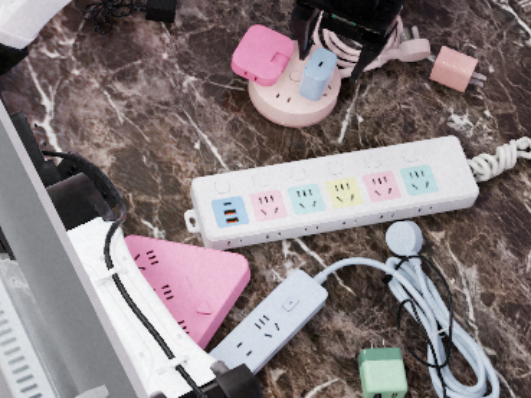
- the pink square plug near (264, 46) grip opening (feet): 0.2
